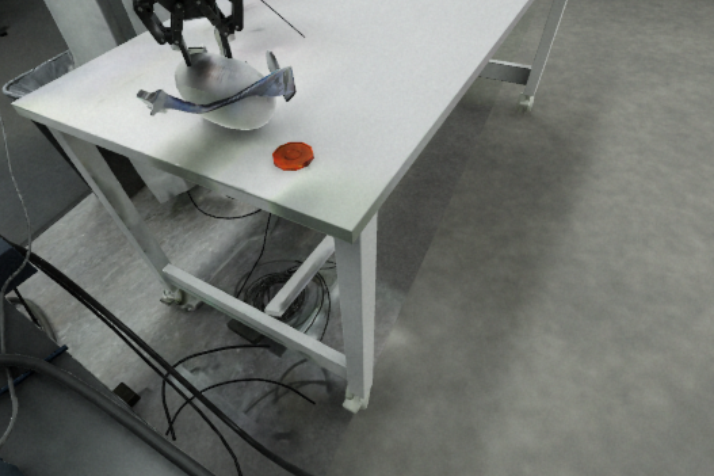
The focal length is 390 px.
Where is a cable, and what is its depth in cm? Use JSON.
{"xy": [100, 309], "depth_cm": 67.8}
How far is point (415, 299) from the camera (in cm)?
129.9
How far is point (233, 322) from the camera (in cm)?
126.7
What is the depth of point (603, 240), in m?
1.383
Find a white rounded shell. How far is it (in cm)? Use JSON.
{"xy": [201, 87], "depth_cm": 58.3}
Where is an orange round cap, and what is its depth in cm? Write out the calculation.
Position in the image: (298, 157)
Opposite edges: (272, 156), (314, 156)
Size in pixels = 314 − 272 = 42 px
Actual size ≈ 6.4 cm
Distance = focal length × actual size ÷ size in pixels = 390 × 6.4 ÷ 42 = 59.4 cm
